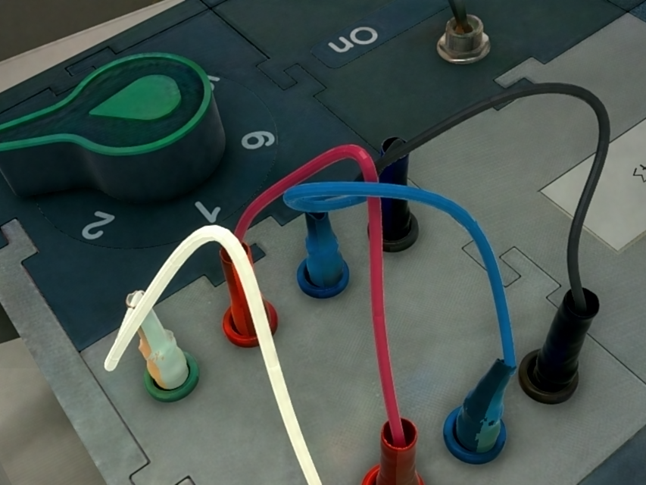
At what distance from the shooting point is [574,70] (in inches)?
10.17

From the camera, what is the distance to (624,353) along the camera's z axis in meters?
0.197

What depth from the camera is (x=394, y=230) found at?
21.8cm

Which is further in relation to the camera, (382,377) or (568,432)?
(568,432)

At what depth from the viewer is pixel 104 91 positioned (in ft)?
0.797

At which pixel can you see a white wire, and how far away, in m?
[123, 337], 0.144 m

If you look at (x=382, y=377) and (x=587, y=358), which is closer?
(x=382, y=377)

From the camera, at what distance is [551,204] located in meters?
0.226

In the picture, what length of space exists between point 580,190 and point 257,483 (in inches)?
4.60

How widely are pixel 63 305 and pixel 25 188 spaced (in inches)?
1.73

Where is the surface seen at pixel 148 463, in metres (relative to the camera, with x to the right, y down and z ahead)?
(-0.040, 0.050, 0.191)

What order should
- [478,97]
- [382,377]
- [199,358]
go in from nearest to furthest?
[382,377]
[199,358]
[478,97]

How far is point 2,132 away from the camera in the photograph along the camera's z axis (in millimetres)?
236

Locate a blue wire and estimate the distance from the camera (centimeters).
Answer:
(294, 197), 13.2 centimeters

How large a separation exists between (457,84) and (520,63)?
0.022 metres

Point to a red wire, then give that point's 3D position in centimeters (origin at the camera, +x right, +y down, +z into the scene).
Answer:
[395, 418], at (1.3, 3.2, 15.4)

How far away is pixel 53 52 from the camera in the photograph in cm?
43.2

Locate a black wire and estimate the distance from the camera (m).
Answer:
[572, 263], 0.165 m

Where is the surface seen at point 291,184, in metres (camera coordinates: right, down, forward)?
(-0.006, -0.010, 0.149)

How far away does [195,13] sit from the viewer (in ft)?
0.971

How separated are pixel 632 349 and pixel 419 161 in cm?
7.9
